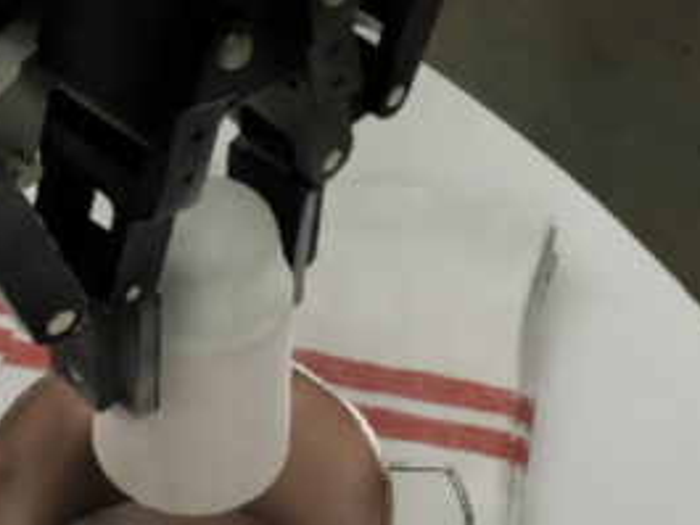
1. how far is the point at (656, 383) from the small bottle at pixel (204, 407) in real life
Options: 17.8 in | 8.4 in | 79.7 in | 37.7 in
8.4 in
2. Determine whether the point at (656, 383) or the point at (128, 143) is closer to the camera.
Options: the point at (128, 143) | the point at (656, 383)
the point at (128, 143)
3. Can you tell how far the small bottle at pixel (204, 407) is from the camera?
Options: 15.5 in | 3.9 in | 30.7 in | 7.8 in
15.5 in
